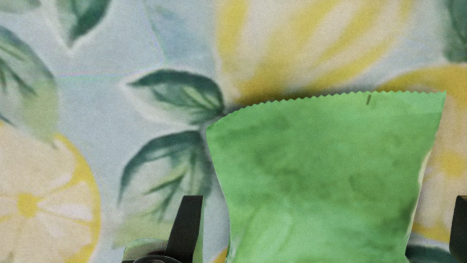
The spot at pixel 405,128 — how far ahead of the fingertips along the approach axis, in m? Tell me briefly. Approx. 0.008m.
Aligning with the spot at pixel 201,67. Lateral correction? Vertical correction, in m? Answer in a sentence. Shift 0.045m to the left and 0.049m up.
Is the spot at pixel 405,128 sitting left or right of the fingertips? Tell me briefly. Right.
Move the end effector until it points at the spot at pixel 465,128 — how far in each direction, sideways and vertical, in m? Answer in a sentence. Move the gripper 0.055m to the right and 0.027m up.
Where is the spot at pixel 405,128 vertically relative to where my hand is pointing, in the wrist camera image, in m? Tell me briefly. Just 0.028m up.
